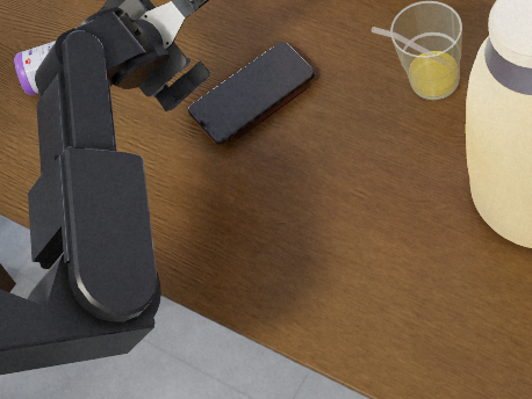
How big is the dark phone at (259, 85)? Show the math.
Actual size ~ 15.7 cm
Edge pixels: (201, 128), (300, 56)
Size in the image = sqrt((300 - 201)**2 + (128 - 56)**2) = 122 px
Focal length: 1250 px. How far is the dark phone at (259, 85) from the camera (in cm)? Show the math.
Distance = focal length * actual size / size in the image = 1250 * 15.7 / 122 = 160.9 cm
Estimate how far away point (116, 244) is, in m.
1.130
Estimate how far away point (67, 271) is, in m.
1.111
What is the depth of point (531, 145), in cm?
123.7
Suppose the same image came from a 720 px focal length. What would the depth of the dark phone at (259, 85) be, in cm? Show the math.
Distance = focal length * actual size / size in the image = 720 * 15.7 / 122 = 92.7 cm
